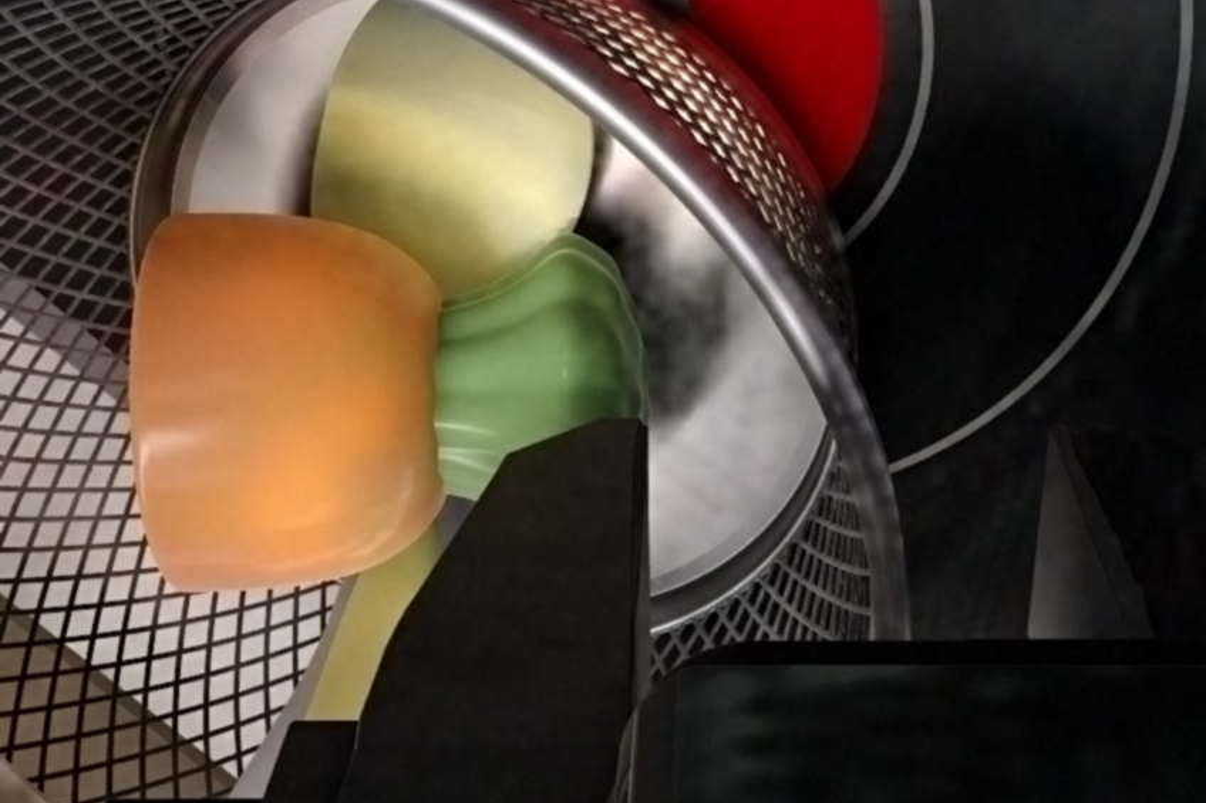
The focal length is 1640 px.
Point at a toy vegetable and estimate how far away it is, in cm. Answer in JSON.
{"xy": [236, 336], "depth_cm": 14.4}
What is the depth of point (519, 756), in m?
0.095
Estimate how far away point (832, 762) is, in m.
0.060
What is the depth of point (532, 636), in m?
0.104
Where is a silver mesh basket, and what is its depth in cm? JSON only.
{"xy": [784, 385], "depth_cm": 17.5}
